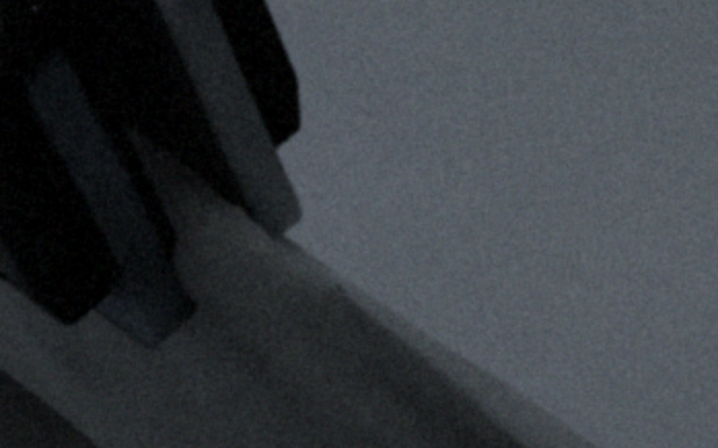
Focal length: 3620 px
Of the spot at <552, 276> and the spot at <249, 38>, the shallower in depth is the spot at <249, 38>.
Between the spot at <542, 303> and the spot at <422, 1>, the one that lies farther from the camera is the spot at <422, 1>.
Between the spot at <560, 68> and the spot at <50, 436>, the lens is nearest to the spot at <50, 436>.
From the spot at <289, 294> to the spot at <50, 436> it is 9.9 cm.
In this image, the depth of the spot at <289, 294> is roughly 33.0 cm.
